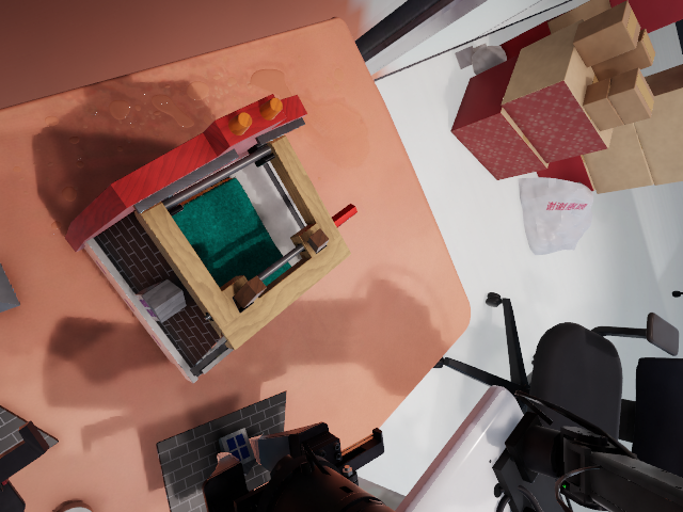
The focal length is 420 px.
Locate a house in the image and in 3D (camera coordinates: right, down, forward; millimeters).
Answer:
(170,175), at (-89, -42, 219)

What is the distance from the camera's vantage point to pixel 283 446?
326mm

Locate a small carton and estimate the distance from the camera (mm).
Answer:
(634, 86), 1309 mm

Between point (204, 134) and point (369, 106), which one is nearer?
point (204, 134)

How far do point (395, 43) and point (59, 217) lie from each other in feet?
1.656

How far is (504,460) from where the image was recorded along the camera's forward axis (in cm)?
58.3

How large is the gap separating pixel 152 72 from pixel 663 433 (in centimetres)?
182.8

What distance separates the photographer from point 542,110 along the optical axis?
1500mm

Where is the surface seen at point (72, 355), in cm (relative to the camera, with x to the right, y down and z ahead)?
(-21.8, 8.1, 34.2)

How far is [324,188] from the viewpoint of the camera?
497mm

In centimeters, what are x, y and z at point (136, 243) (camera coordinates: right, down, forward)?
(-13.3, -0.8, 27.3)

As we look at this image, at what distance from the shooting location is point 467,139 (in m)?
1.740

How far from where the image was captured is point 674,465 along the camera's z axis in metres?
1.384

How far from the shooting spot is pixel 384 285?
0.538m

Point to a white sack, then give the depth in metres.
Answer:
(543, 211), 1.956 metres

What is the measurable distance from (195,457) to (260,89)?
14.35 inches

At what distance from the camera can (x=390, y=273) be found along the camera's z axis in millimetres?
545

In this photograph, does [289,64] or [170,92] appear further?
[289,64]

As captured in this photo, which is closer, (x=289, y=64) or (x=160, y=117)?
(x=160, y=117)

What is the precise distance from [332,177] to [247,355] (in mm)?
226
